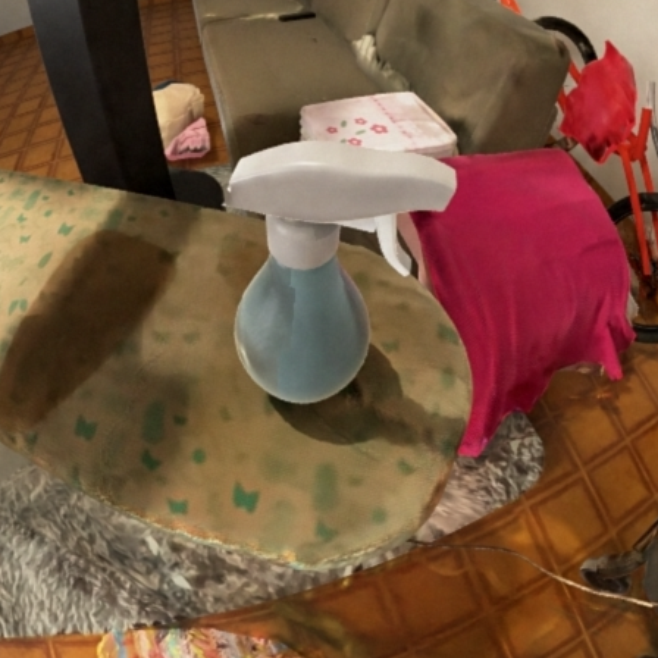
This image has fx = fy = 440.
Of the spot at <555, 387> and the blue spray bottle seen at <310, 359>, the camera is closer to the blue spray bottle seen at <310, 359>.
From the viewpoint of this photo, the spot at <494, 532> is 94.9 cm away.
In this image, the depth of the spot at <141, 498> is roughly 24.6 cm.
